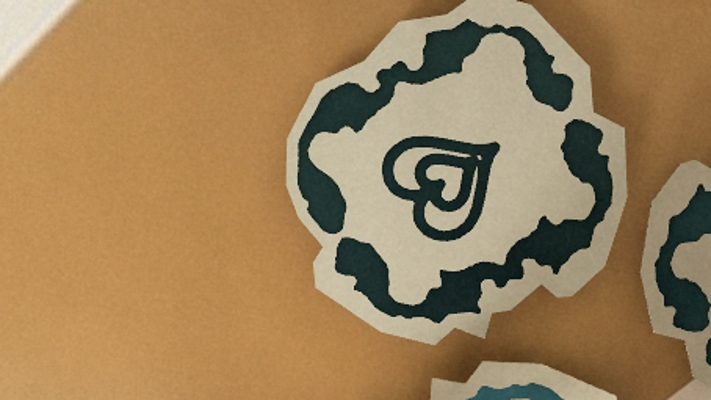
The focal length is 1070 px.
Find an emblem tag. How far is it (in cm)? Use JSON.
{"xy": [437, 171], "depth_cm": 18.1}
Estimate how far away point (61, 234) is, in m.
0.19
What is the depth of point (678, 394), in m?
0.20
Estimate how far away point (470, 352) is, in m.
0.19
